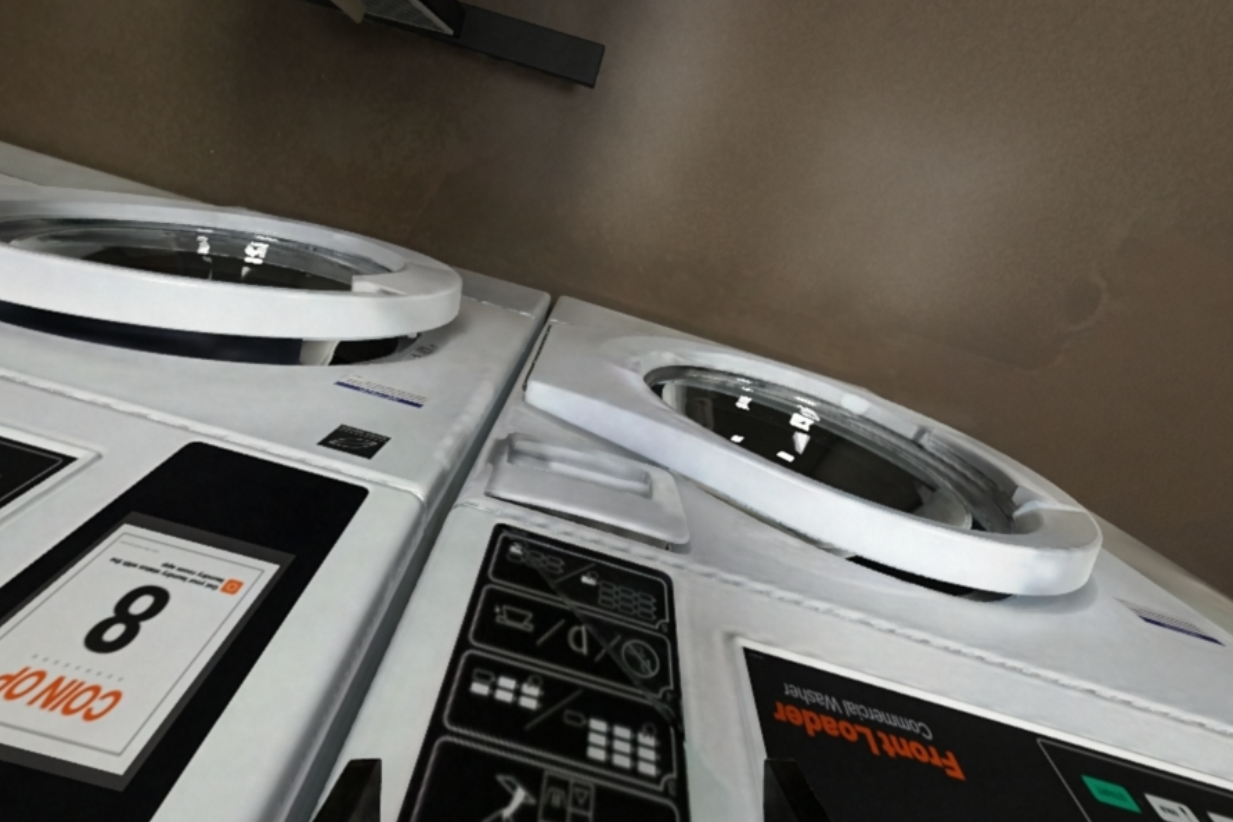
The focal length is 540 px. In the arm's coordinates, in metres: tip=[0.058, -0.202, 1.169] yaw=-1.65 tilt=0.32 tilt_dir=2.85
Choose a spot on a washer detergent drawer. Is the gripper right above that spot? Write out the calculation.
Washer detergent drawer: at (532, 461)
Going straight down, the gripper lands at: (601, 274)
Gap right in the image ≈ -0.046 m
Gap up in the image ≈ -0.052 m
Image right, in the arm's axes = (cos(yaw), sin(yaw)) = (cos(-1.65), sin(-1.65)) = (-0.079, -0.997)
Image up, in the arm's axes = (-sin(yaw), cos(yaw)) = (0.997, -0.079)
Move = gap right · image right + gap up · image up = -0.046 · (-0.079, -0.997) + (-0.052) · (0.997, -0.079) = (-0.048, 0.050) m
Target = tip + move = (0.058, -0.202) + (-0.048, 0.050) = (0.010, -0.152) m
Length of the move = √((-0.048)² + 0.050²) = 0.069 m
Lined up (within 0.02 m)? 0.069 ≥ 0.02, so no
